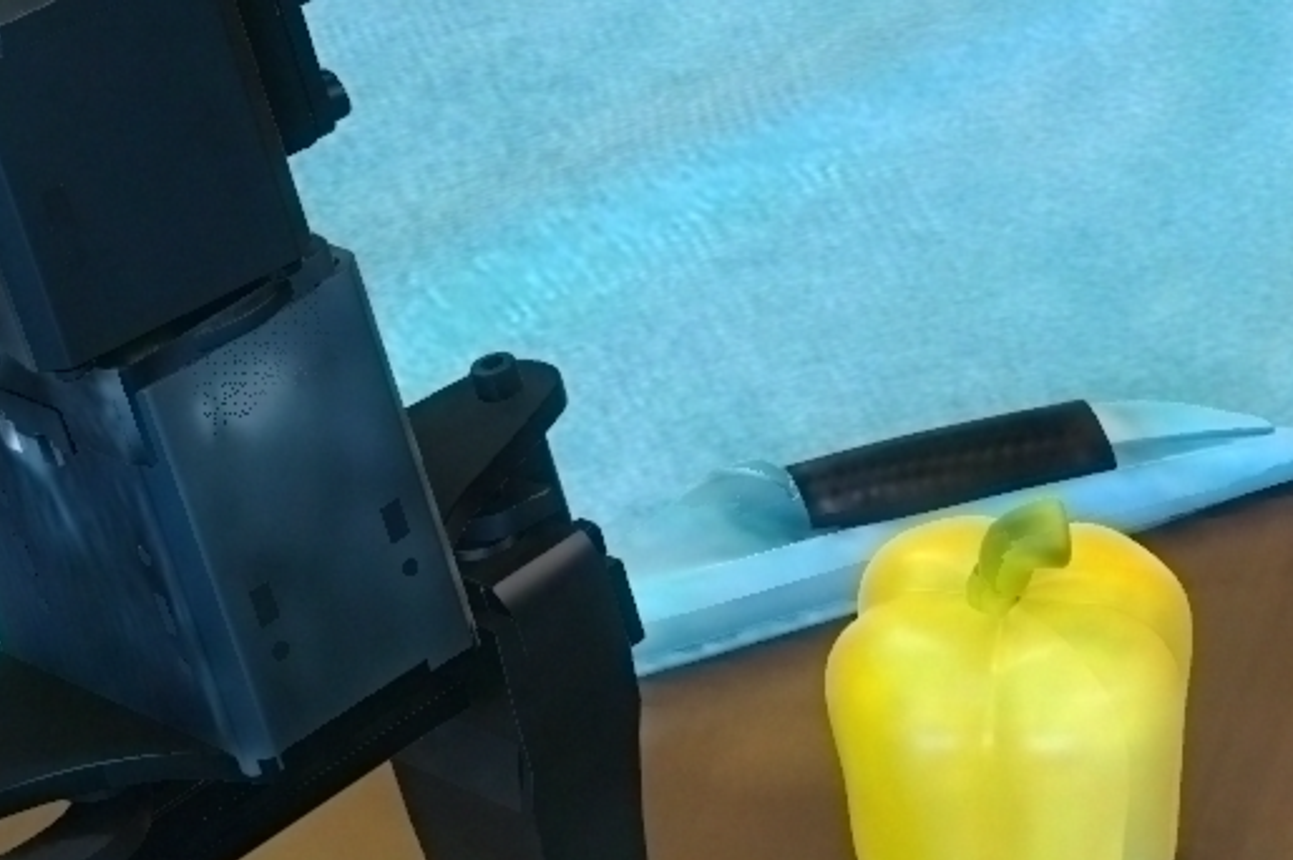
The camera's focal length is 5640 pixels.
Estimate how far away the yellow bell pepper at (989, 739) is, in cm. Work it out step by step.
Real size ≈ 4.5 cm
Edges: (832, 735), (1181, 745)
Apparent size = √((1181 - 832)² + (745 - 735)²) = 349 px
Distance = focal length × real size / apparent size = 5640 × 4.5 / 349 = 72.7 cm
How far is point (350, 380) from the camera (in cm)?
52.7
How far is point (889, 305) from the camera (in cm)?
85.7
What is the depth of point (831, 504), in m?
0.80
